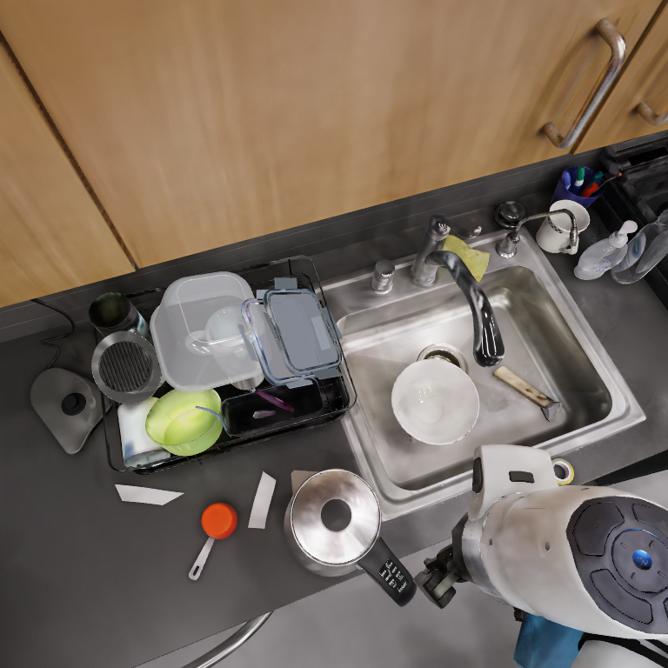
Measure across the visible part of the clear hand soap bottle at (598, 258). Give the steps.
Actual size ~ 13.0 cm
Edge pixels: (575, 275), (627, 238)
Size in pixels = sqrt((627 - 575)**2 + (275 - 238)**2) = 64 px
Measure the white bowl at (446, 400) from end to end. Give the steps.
Actual size ~ 17.7 cm
Edge pixels: (391, 402), (479, 402)
Size in pixels = 479 - 391 = 88 px
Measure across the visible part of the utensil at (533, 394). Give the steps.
Actual size ~ 15.0 cm
Edge pixels: (500, 367), (556, 412)
Size in pixels = sqrt((556 - 500)**2 + (412 - 367)**2) = 72 px
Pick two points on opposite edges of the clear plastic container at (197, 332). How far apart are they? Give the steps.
Actual size ~ 17.4 cm
Edge pixels: (195, 274), (214, 387)
Size in pixels = sqrt((214 - 195)**2 + (387 - 274)**2) = 115 px
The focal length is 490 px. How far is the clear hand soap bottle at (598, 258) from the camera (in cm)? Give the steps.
Distance from the camera = focal length * actual size / size in pixels = 490 * 13.0 / 64 = 99.5 cm
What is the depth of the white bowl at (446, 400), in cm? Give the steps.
Distance from the camera = focal length * actual size / size in pixels = 490 * 17.7 / 88 = 98.6 cm
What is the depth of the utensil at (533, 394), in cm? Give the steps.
Distance from the camera = focal length * actual size / size in pixels = 490 * 15.0 / 72 = 102.1 cm
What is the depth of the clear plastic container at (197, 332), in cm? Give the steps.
Distance from the camera = focal length * actual size / size in pixels = 490 * 17.4 / 115 = 74.1 cm
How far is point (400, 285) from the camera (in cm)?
103.1
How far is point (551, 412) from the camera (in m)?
1.053
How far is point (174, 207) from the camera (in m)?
0.389
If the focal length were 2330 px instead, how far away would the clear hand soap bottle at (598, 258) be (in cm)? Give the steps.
Distance from the camera = focal length * actual size / size in pixels = 2330 * 13.0 / 64 = 473.3 cm
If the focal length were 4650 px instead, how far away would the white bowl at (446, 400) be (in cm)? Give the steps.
Distance from the camera = focal length * actual size / size in pixels = 4650 * 17.7 / 88 = 935.3 cm
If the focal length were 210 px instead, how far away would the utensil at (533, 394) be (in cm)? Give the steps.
Distance from the camera = focal length * actual size / size in pixels = 210 * 15.0 / 72 = 43.8 cm
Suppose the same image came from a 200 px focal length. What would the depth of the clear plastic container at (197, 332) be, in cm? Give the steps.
Distance from the camera = focal length * actual size / size in pixels = 200 * 17.4 / 115 = 30.3 cm
